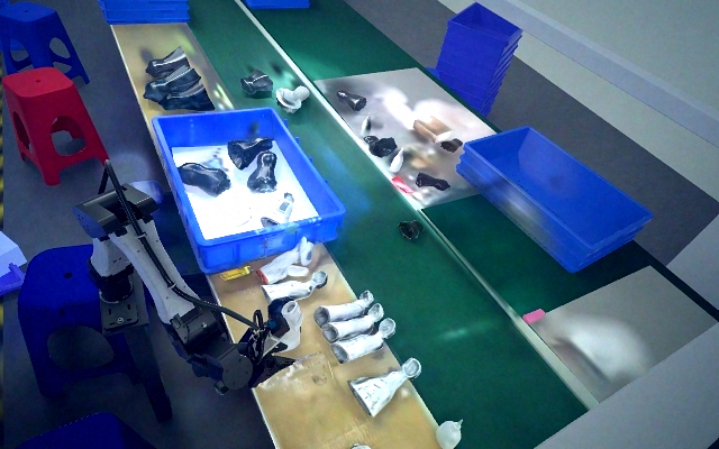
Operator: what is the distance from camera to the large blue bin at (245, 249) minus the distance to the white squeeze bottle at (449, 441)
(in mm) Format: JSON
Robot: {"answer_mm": 251}
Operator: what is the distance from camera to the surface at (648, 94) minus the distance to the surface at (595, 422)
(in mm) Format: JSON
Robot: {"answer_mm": 350}
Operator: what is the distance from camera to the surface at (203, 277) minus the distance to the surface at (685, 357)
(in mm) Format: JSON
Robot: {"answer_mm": 1539}
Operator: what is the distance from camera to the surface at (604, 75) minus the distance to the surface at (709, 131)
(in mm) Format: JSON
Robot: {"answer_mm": 97}
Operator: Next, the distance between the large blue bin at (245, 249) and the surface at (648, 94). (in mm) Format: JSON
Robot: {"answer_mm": 931}
